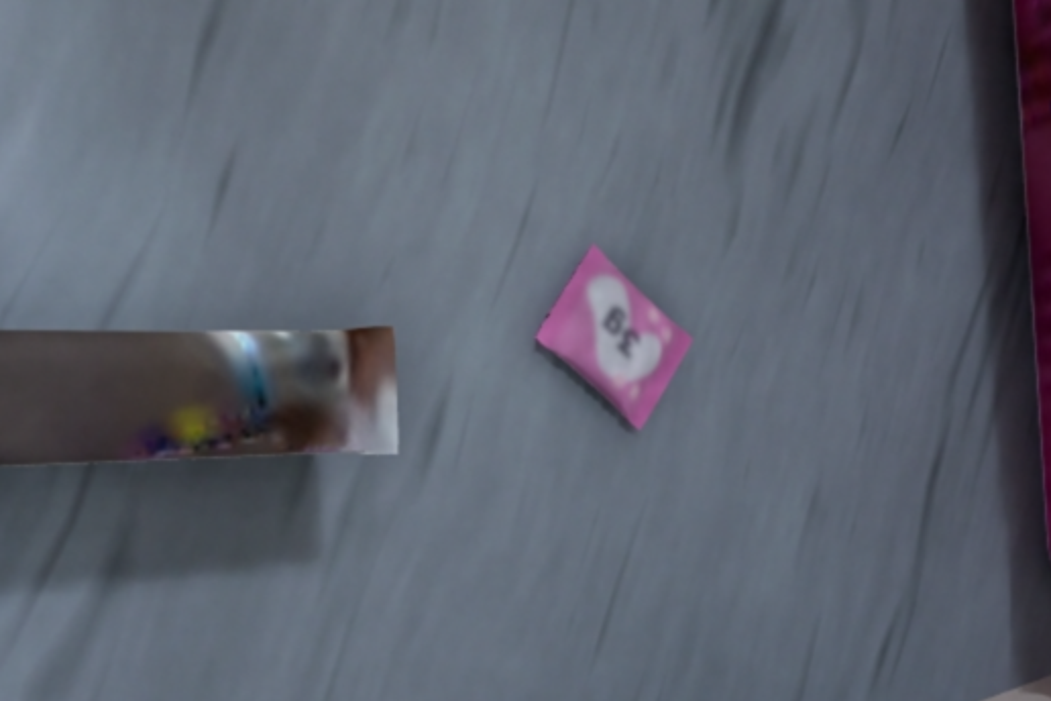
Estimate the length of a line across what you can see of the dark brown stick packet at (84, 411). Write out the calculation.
Real span ≈ 2.0 cm
Opposite edges: (84, 330), (84, 462)
Apparent span = 462 − 330 = 132 px
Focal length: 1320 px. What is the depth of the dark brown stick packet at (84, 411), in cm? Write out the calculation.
Depth = focal length × real span / apparent span = 1320 × 2.0 / 132 = 20.0 cm
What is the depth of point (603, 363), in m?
0.288
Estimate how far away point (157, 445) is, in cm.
20.6
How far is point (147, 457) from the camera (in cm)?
20.6
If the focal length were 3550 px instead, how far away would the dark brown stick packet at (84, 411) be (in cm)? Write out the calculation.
Depth = focal length × real span / apparent span = 3550 × 2.0 / 132 = 53.8 cm
